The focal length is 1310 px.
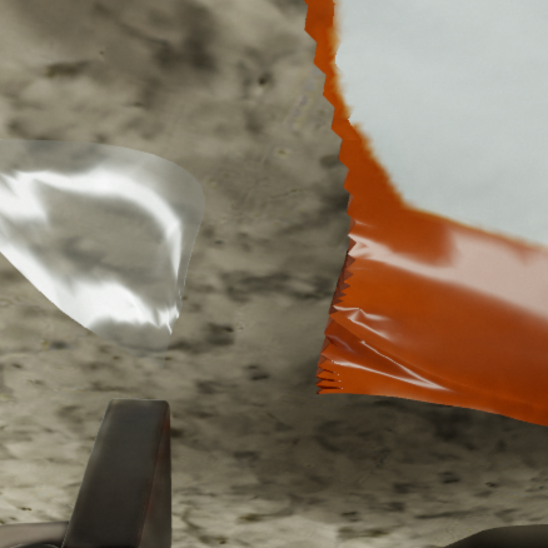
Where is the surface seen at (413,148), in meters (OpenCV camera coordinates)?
(0.018, -0.016, 0.166)

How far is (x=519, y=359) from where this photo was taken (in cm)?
18.1

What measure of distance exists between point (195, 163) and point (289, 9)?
0.040 metres

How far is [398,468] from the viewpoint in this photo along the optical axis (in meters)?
0.326

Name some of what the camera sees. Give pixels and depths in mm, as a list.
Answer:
- clear plastic scrap (129, 233): 196 mm

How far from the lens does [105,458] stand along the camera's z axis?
139mm

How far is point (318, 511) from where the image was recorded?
1.149 ft

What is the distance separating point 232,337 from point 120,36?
0.088m

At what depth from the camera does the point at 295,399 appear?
0.298m

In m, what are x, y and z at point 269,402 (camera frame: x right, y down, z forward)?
(-0.001, 0.029, 0.300)

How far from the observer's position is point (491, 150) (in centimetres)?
16.3

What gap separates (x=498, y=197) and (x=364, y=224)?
18mm

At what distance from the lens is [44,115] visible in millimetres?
221

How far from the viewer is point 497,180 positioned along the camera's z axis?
165 millimetres
